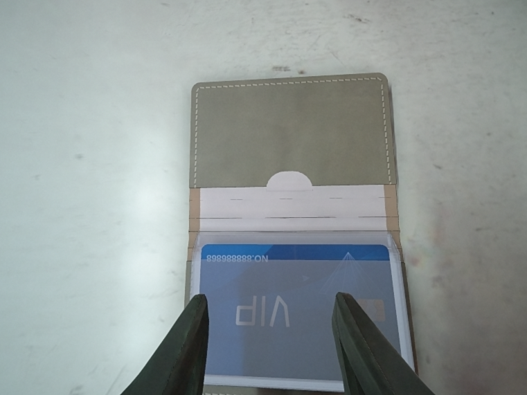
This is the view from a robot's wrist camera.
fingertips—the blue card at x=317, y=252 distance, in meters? 0.038 meters
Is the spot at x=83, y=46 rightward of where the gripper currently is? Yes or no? no
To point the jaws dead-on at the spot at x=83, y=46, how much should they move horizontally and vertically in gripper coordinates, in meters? 0.117 meters to the left, 0.074 meters up
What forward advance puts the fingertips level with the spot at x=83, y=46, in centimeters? 12.9 centimeters
